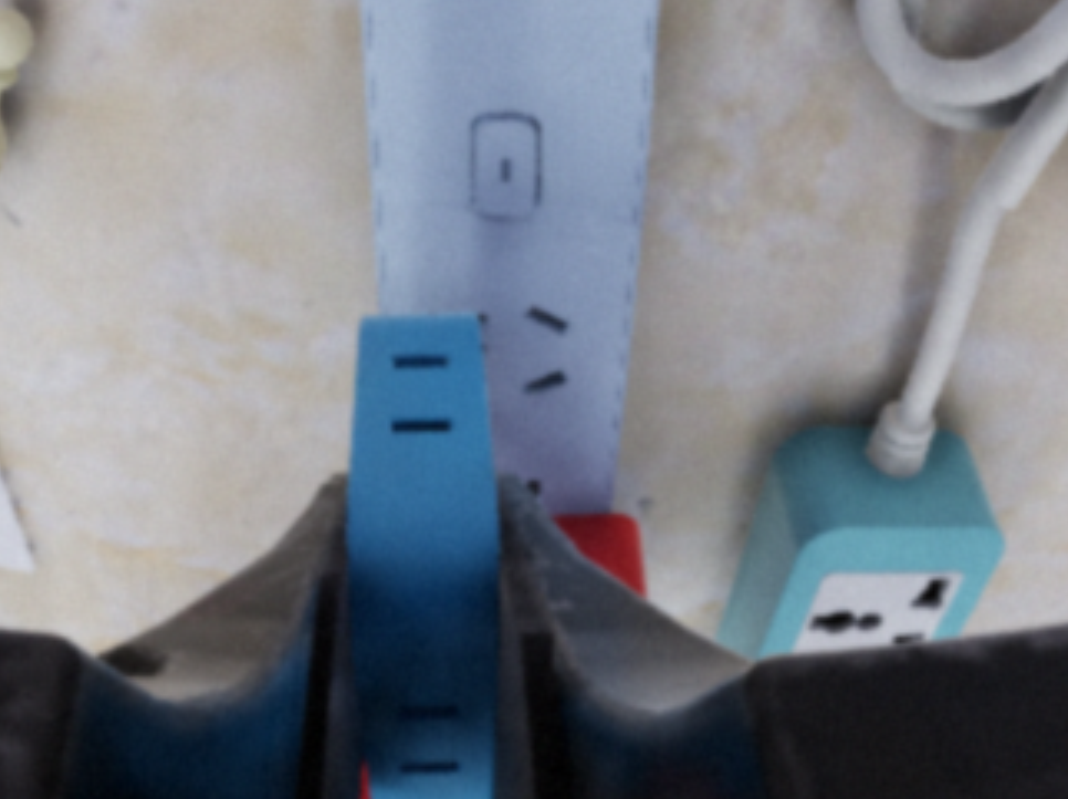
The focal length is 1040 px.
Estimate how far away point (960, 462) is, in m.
0.21
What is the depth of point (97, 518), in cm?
26.0
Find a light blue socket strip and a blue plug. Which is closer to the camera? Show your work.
Light blue socket strip: pixel (479, 74), depth ≈ 15.5 cm
Blue plug: pixel (439, 396), depth ≈ 12.5 cm
Compare the depths: 12.5 < 15.5
Closer: blue plug
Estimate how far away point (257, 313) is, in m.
0.22
